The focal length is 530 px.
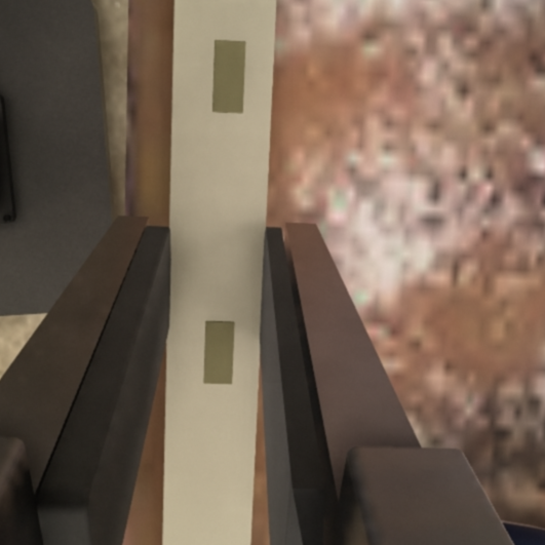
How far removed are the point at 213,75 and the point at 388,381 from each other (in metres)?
0.045

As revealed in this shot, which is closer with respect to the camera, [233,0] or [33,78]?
[233,0]

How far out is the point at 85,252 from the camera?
81.1 cm

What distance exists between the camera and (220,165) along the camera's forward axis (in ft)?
0.227

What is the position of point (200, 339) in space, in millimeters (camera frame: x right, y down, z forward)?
(-10, 9, 73)

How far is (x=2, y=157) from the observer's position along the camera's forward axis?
770mm

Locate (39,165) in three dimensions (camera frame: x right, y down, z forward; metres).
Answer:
(-0.355, -0.163, 0.787)

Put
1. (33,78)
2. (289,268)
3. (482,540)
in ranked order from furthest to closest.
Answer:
(33,78) → (289,268) → (482,540)

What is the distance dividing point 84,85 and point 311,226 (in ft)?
2.654

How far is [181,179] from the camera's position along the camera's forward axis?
0.069 m

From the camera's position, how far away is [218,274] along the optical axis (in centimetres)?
7.2

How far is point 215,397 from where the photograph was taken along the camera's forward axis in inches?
2.96

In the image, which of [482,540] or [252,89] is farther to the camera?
[252,89]

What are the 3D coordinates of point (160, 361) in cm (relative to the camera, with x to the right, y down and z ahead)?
(-1.4, 1.1, 6.5)

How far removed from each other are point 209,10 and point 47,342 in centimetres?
4.6

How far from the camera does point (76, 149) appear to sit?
78.7cm

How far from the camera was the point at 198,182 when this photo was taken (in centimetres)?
7.0

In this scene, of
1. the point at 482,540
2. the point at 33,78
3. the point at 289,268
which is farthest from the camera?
the point at 33,78

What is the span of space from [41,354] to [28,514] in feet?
0.049

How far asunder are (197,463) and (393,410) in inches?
1.76

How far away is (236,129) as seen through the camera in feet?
0.225

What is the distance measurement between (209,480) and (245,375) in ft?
0.055
